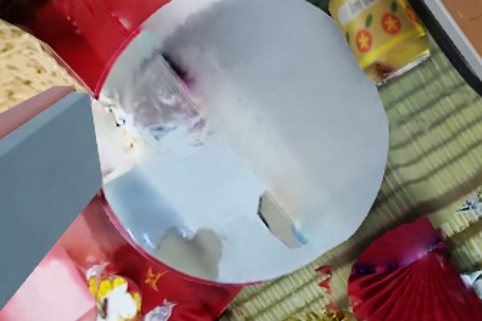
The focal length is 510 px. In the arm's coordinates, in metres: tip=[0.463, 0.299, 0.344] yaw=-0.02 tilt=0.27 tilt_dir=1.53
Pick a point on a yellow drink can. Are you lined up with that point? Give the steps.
Yellow drink can: pixel (385, 33)
Where the gripper would land: (300, 90)
Offset right in the picture ≈ 0.072 m
Offset up in the picture ≈ 0.050 m
Picture right, in the arm's axes = (cos(yaw), sin(yaw)) = (cos(-0.02), sin(-0.02)) = (1.000, -0.020)
Picture up, in the arm's axes = (-sin(yaw), cos(yaw)) = (0.020, 1.000)
Move = offset right × picture right + offset up × picture up = 0.072 × (1.000, -0.020) + 0.050 × (0.020, 1.000) = (0.073, 0.049) m
Target = tip + move = (0.463, 0.299) + (0.073, 0.049) = (0.536, 0.348) m
Length of the move = √(0.073² + 0.049²) = 0.088 m
Lined up (within 0.02 m)? 0.088 ≥ 0.02, so no
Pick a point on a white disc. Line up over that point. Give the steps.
White disc: pixel (202, 214)
Where the gripper would land: (300, 90)
Offset right in the picture ≈ -0.088 m
Offset up in the picture ≈ -0.113 m
Picture right, in the arm's axes = (cos(yaw), sin(yaw)) = (cos(-0.02), sin(-0.02)) = (1.000, -0.020)
Picture up, in the arm's axes = (-sin(yaw), cos(yaw)) = (0.020, 1.000)
Move = offset right × picture right + offset up × picture up = -0.088 × (1.000, -0.020) + (-0.113) × (0.020, 1.000) = (-0.090, -0.111) m
Target = tip + move = (0.463, 0.299) + (-0.090, -0.111) = (0.373, 0.188) m
Length of the move = √((-0.090)² + (-0.111)²) = 0.143 m
Lined up to begin with (within 0.02 m)? 0.143 ≥ 0.02, so no
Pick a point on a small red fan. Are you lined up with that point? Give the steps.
Small red fan: pixel (395, 271)
Where the gripper would land: (300, 90)
Offset right in the picture ≈ 0.095 m
Offset up in the picture ≈ -0.175 m
Picture right, in the arm's axes = (cos(yaw), sin(yaw)) = (cos(-0.02), sin(-0.02)) = (1.000, -0.020)
Picture up, in the arm's axes = (-sin(yaw), cos(yaw)) = (0.020, 1.000)
Move = offset right × picture right + offset up × picture up = 0.095 × (1.000, -0.020) + (-0.175) × (0.020, 1.000) = (0.091, -0.177) m
Target = tip + move = (0.463, 0.299) + (0.091, -0.177) = (0.554, 0.122) m
Length of the move = √(0.091² + (-0.177)²) = 0.199 m
Lined up (within 0.02 m)? 0.199 ≥ 0.02, so no
